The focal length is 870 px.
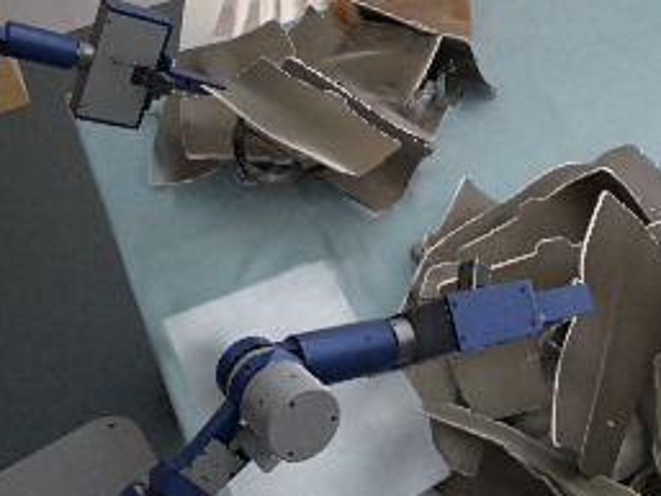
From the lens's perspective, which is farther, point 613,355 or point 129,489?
point 613,355

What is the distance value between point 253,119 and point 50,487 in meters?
0.761

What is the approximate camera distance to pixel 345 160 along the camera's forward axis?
1.176 meters

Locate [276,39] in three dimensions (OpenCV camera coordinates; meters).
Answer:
(-0.091, -0.363, 1.504)

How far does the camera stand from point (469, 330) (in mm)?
650

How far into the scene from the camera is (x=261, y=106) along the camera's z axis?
121.9 centimetres

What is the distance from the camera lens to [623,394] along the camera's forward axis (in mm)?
867

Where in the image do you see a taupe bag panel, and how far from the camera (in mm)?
(623, 281), 890 mm

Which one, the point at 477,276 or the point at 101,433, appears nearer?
the point at 477,276

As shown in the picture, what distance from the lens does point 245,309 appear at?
116.4 centimetres

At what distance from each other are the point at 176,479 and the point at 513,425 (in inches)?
17.86

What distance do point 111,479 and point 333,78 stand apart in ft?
2.498

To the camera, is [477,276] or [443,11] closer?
[477,276]

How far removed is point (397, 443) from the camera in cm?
95.1

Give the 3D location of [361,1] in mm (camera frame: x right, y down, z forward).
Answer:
(57, -444, 1535)

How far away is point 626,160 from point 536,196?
0.147 metres

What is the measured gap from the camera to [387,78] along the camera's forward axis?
142.7cm

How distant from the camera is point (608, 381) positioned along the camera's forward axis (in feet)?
2.817
